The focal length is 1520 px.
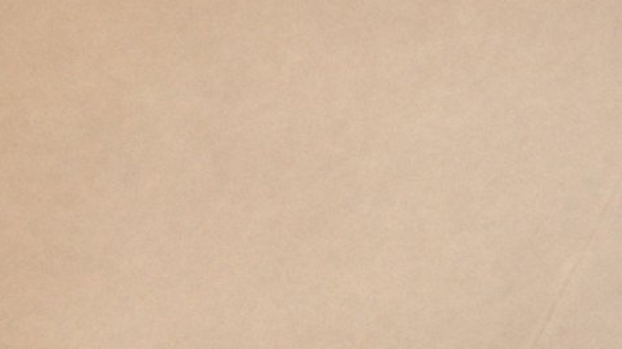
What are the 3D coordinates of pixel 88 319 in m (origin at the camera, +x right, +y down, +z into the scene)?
(-0.030, 0.020, 0.206)

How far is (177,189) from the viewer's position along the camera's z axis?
0.19 meters

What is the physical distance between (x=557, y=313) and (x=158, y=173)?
2.89 inches

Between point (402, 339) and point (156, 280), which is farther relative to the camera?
point (402, 339)

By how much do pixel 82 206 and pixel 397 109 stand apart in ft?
0.14

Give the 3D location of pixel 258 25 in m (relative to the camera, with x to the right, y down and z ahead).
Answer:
(-0.006, -0.018, 0.180)

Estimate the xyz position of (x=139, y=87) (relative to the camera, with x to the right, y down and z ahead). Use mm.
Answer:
(-20, -10, 181)

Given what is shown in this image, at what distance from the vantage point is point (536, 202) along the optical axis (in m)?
0.21

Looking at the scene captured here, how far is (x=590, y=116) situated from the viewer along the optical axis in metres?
0.20

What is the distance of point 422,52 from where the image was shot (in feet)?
0.62

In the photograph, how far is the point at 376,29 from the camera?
18.5 centimetres

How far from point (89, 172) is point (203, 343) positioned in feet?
0.13

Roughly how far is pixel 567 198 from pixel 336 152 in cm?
3.7

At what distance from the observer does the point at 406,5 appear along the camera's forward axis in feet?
0.60

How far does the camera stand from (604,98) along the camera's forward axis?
203 mm

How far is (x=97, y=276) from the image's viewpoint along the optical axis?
0.658ft

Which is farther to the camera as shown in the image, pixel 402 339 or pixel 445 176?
pixel 402 339

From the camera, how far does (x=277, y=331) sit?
0.716 feet

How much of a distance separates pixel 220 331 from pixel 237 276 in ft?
0.04
